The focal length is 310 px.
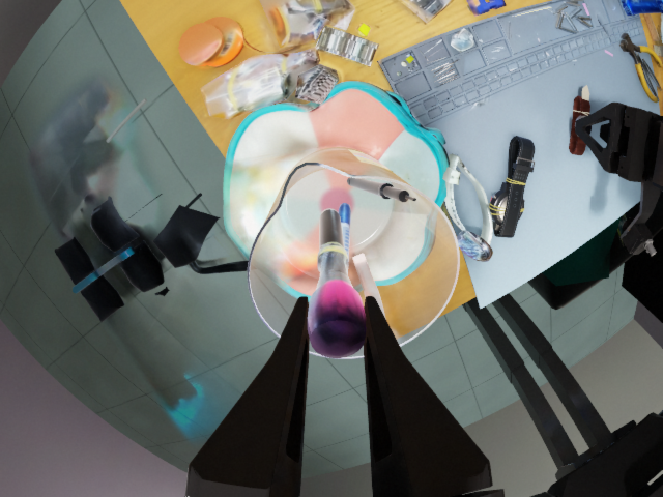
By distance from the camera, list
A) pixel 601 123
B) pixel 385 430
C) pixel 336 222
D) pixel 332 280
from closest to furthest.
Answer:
pixel 385 430, pixel 332 280, pixel 336 222, pixel 601 123

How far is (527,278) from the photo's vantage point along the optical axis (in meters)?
0.362

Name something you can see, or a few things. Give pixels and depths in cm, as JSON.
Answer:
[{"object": "orange disc", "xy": [227, 35], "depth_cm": 21.5}, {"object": "black handled brush", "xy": [328, 309], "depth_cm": 10.8}, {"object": "silver watch bracelet links", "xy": [336, 39], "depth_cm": 22.8}, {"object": "black strap watch", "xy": [510, 221], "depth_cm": 29.5}]

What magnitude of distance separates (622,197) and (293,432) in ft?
1.711

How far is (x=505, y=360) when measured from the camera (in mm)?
710

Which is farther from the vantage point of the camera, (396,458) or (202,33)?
(202,33)

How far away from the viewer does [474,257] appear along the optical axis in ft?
1.028

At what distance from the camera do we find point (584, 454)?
0.395m

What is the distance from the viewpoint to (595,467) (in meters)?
0.295

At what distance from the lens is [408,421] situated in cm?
6.3

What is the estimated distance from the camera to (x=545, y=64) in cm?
23.7

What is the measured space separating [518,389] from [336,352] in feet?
2.673

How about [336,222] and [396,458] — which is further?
[336,222]

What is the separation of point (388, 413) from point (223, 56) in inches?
11.17

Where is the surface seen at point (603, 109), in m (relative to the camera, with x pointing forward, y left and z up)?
(0.188, -0.256, 0.131)

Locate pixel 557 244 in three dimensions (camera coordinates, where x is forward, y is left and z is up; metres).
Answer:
(0.341, -0.309, 0.005)

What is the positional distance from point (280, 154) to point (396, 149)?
10.7cm

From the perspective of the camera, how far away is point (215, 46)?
0.211 meters
